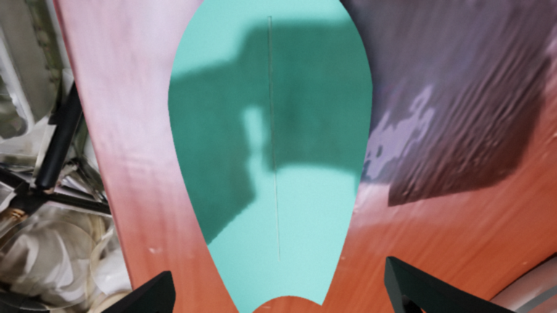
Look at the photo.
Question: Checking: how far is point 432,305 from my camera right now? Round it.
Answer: 3 inches

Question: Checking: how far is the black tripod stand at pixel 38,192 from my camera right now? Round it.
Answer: 17 inches

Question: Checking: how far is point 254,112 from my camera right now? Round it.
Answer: 4 inches

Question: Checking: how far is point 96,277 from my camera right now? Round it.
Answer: 20 inches

